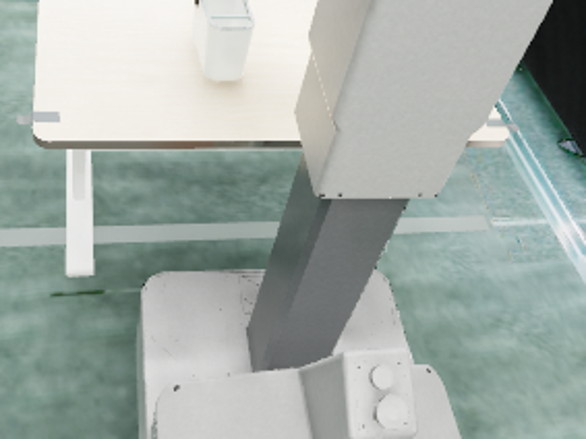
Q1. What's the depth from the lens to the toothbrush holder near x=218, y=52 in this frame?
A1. The distance between the lens and the toothbrush holder near x=218, y=52 is 1156 millimeters.

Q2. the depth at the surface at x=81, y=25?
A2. Measured from the camera, the surface at x=81, y=25 is 1232 millimeters away.

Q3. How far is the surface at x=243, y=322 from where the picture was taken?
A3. The image puts the surface at x=243, y=322 at a depth of 1386 millimeters.

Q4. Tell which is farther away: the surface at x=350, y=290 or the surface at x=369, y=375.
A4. Comparing the surface at x=369, y=375 and the surface at x=350, y=290, the more distant object is the surface at x=350, y=290.

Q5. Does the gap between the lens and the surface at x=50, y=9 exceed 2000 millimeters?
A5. No

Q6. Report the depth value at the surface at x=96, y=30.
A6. From the viewpoint of this photo, the surface at x=96, y=30 is 1233 millimeters away.

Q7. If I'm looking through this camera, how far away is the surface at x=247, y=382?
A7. Measured from the camera, the surface at x=247, y=382 is 1108 millimeters away.

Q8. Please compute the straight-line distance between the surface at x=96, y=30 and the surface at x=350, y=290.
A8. Taking depth into account, the surface at x=96, y=30 and the surface at x=350, y=290 are 621 millimeters apart.

